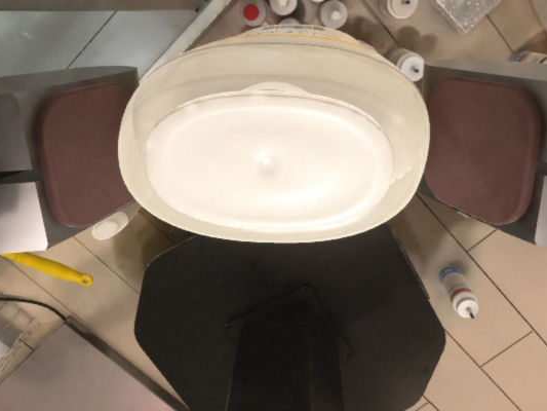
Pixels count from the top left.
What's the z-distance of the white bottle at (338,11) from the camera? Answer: 83.9 centimeters.
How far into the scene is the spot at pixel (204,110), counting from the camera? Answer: 9.2 centimeters.
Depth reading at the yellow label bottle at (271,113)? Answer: 9.2 centimeters.
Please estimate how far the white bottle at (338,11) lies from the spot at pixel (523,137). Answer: 80.0 centimeters.
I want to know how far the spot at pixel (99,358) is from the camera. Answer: 128.5 centimeters.
